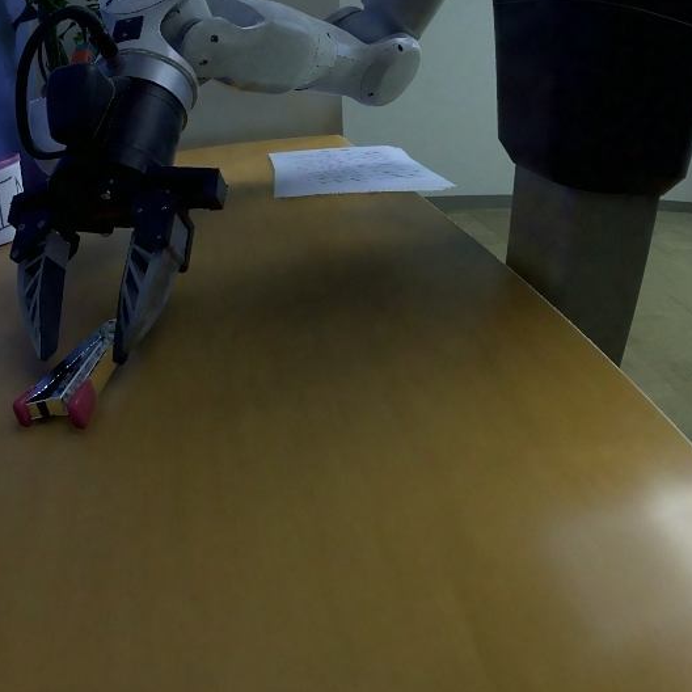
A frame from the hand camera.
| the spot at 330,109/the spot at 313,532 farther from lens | spot at 330,109 |
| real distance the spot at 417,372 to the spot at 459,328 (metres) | 0.057 |
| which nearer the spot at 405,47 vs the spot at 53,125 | spot at 53,125 |
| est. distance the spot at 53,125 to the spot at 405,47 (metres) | 0.436 |
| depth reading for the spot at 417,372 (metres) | 0.282 |
